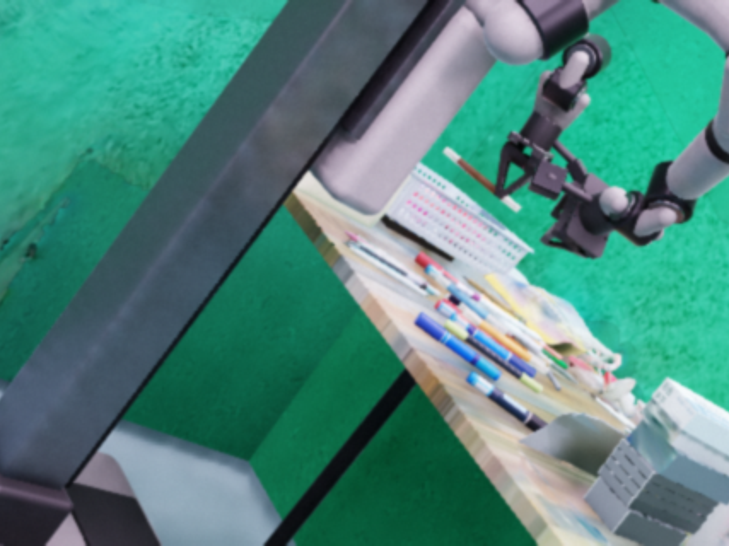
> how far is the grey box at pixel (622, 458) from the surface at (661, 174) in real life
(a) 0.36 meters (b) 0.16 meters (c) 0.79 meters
(a) 0.36 meters
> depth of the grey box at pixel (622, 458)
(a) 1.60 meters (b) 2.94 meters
(a) 1.60 meters
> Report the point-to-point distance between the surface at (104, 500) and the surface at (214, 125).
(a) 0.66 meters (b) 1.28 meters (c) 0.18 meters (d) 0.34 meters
(a) 0.66 meters
